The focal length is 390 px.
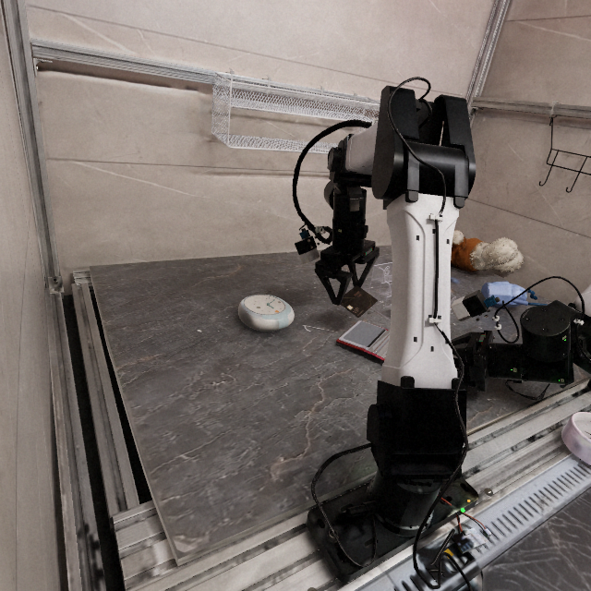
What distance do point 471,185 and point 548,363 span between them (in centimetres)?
32.7

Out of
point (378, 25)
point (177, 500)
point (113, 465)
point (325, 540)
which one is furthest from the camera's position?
point (378, 25)

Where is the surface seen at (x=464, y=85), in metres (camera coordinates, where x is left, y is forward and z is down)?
(-0.533, 1.249, -0.665)

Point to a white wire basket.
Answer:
(307,112)

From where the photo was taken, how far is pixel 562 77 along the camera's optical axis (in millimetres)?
1062

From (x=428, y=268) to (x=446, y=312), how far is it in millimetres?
48

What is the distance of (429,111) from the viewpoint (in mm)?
431

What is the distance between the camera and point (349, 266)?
80.6 centimetres

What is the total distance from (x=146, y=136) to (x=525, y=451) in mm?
919

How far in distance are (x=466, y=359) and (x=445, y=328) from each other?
27.6cm

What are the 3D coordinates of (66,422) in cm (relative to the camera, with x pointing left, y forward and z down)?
(32.7, 56.3, 18.1)

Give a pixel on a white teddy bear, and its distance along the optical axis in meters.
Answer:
(476, 252), 1.151 meters

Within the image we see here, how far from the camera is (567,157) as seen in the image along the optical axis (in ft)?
3.536

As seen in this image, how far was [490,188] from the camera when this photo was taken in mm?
1275

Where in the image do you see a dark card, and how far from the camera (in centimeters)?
[359,302], 77.1 centimeters

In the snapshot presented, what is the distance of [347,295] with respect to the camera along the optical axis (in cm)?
77.6

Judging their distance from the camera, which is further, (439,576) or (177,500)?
(177,500)

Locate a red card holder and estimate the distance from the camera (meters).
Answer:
[358, 341], 0.734 meters

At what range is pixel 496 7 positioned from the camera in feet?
3.800

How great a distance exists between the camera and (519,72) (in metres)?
1.154

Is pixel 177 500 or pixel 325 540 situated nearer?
pixel 325 540
